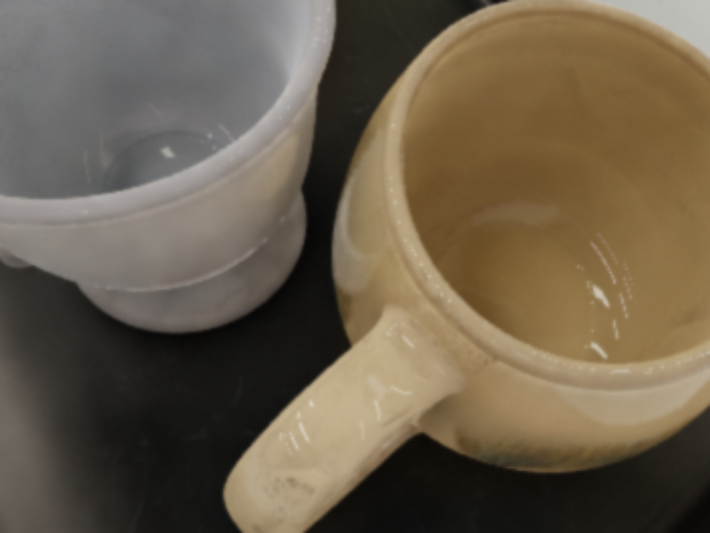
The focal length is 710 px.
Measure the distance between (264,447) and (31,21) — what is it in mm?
115

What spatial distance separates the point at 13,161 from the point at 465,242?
118 mm

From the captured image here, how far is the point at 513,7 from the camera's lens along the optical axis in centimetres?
14.4

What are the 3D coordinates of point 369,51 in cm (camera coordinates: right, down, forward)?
(0.6, -7.6, 24.9)

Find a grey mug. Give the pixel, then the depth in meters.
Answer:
[129,165], 0.204 meters

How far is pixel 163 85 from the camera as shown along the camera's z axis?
0.203 m

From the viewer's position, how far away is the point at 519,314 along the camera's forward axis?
0.207m

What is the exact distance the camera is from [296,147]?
0.487ft

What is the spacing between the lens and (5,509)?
196mm

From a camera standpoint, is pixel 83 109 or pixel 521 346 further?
pixel 83 109

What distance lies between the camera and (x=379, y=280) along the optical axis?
5.32 inches

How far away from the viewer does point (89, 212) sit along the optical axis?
0.388ft

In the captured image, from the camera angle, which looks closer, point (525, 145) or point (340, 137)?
point (525, 145)

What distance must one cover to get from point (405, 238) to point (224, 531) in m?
0.106

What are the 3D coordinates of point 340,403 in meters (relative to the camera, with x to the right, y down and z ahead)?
(-0.001, 0.023, 0.124)

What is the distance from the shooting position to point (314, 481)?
123mm

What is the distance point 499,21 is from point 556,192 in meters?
0.081

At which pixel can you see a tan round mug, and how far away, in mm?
[614, 214], 206 mm

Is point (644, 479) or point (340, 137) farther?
point (340, 137)
